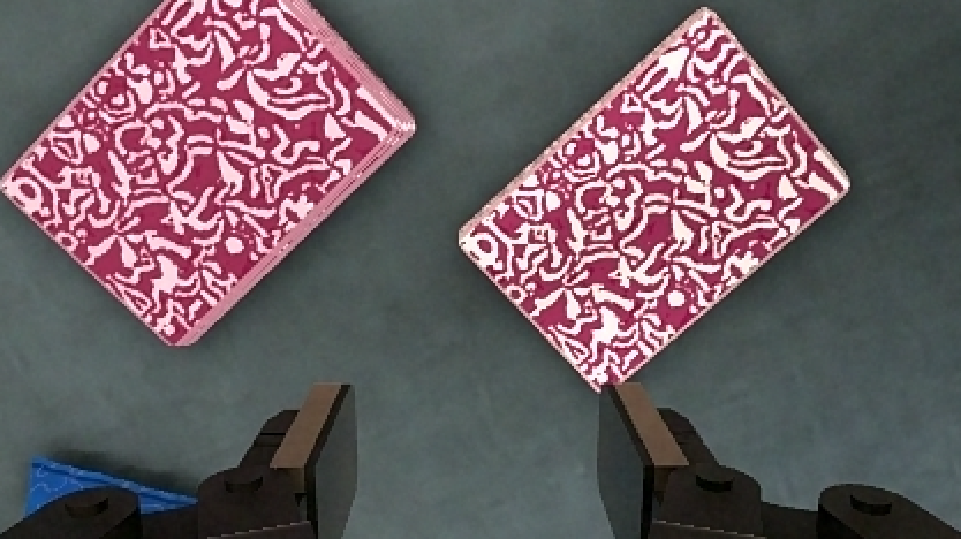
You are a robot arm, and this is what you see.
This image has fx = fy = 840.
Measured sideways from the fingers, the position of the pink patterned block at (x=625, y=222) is 4cm to the right.
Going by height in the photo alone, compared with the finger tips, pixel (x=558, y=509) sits lower.
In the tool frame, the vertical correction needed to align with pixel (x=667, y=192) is 3cm up.
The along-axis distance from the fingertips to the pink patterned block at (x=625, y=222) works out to 9cm.
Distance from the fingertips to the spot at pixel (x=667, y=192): 11cm.
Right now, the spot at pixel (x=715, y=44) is 13cm from the gripper tips.
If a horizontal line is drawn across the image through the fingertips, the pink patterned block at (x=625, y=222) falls above it.
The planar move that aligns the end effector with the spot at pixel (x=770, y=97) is 8cm to the right and 6cm up.
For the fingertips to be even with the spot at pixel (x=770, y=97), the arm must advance 9cm.
